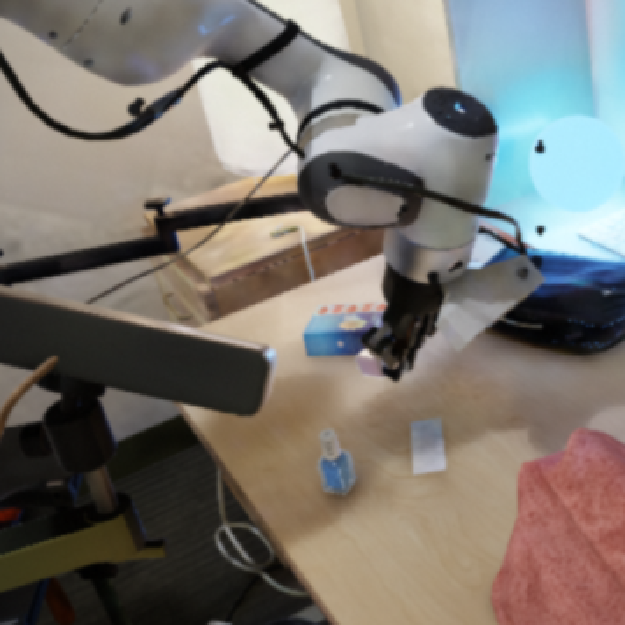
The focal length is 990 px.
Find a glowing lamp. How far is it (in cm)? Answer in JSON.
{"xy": [587, 151], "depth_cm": 142.9}
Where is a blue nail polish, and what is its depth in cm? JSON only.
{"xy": [337, 476], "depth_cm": 102.5}
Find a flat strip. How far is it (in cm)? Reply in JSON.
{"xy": [425, 441], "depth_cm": 109.1}
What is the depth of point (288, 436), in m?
1.145
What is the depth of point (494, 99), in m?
1.519
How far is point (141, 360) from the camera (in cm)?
42.6
